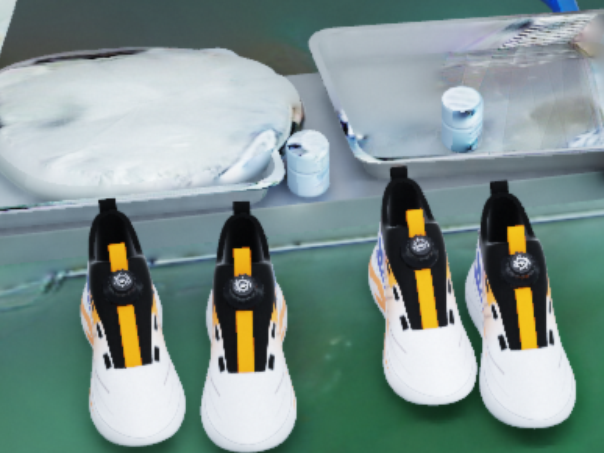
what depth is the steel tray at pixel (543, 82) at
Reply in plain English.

I'd estimate 10.6 feet.

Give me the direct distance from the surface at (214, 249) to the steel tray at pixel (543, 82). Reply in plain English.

I'd say 1.5 feet.

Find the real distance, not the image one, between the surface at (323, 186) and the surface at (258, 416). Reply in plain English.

Close to 1.2 feet.

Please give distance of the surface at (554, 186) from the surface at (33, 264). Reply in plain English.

They're about 2.0 feet apart.

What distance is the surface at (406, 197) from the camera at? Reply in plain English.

9.8 feet.

